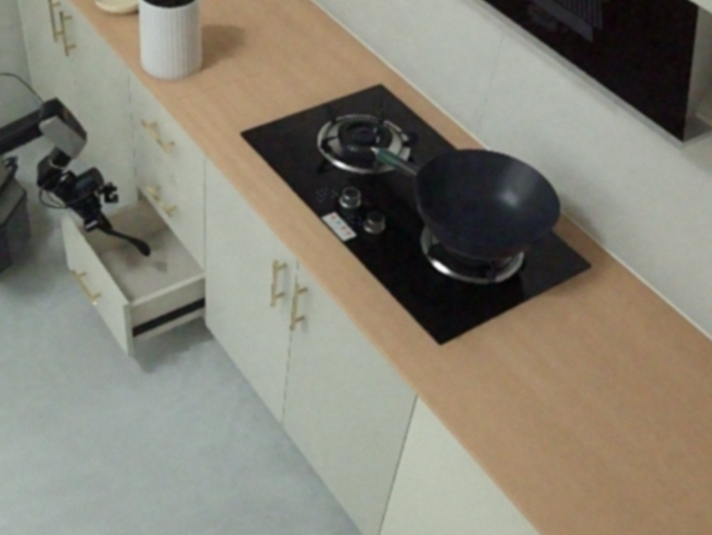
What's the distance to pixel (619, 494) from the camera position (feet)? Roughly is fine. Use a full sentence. Pixel (619, 494) lies at roughly 5 ft from the camera.
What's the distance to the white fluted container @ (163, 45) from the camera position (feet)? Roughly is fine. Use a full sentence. The white fluted container @ (163, 45) lies at roughly 7 ft from the camera.
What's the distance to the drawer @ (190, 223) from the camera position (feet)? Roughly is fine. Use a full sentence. The drawer @ (190, 223) lies at roughly 8 ft from the camera.
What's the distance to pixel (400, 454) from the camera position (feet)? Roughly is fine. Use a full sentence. Pixel (400, 454) lies at roughly 6 ft from the camera.
